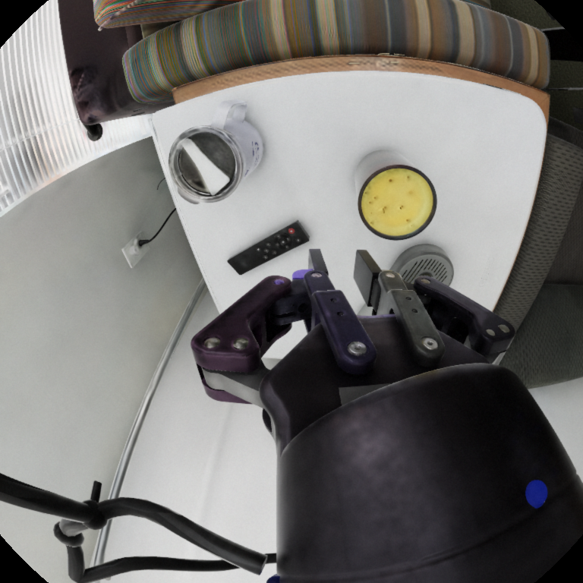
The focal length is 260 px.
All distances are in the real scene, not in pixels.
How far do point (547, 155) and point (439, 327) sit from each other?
507 millimetres

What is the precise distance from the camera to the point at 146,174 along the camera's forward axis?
2.613 ft

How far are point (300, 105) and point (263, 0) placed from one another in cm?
19.9

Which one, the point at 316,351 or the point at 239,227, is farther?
the point at 239,227

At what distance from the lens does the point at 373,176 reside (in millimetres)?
239

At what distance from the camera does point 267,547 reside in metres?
0.442

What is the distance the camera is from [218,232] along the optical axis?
1.427 feet

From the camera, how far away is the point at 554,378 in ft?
1.459

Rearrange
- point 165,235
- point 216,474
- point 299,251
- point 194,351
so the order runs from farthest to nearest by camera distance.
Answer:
point 165,235 → point 216,474 → point 299,251 → point 194,351

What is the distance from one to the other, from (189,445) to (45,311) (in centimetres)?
58.2

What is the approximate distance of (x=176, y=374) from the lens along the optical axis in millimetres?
920

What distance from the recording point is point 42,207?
1.352 ft

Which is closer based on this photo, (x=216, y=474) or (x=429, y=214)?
(x=429, y=214)

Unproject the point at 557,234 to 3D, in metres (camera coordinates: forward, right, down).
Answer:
(0.344, 0.572, -0.122)

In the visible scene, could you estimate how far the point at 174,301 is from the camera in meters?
1.022

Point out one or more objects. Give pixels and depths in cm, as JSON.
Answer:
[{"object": "black remote control", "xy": [288, 234], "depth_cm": 40.2}, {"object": "tumbler mug", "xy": [250, 134], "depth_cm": 27.8}]

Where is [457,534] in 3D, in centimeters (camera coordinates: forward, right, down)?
(1.8, 2.1, 3.0)

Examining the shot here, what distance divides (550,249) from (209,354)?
0.675m
